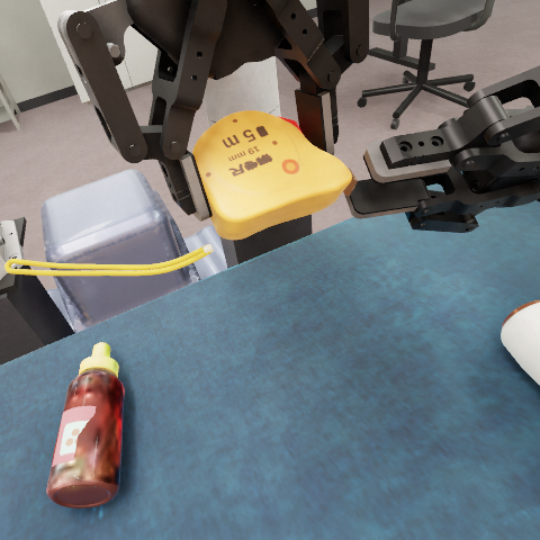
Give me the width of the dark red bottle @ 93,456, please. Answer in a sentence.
Measured across, the dark red bottle @ 93,456 comes to 5.8 cm.
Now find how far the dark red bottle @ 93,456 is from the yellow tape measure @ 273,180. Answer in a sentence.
From the yellow tape measure @ 273,180 to the dark red bottle @ 93,456 it is 28.1 cm.
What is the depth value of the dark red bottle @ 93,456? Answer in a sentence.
The distance from the camera to the dark red bottle @ 93,456 comes out to 34.7 cm.
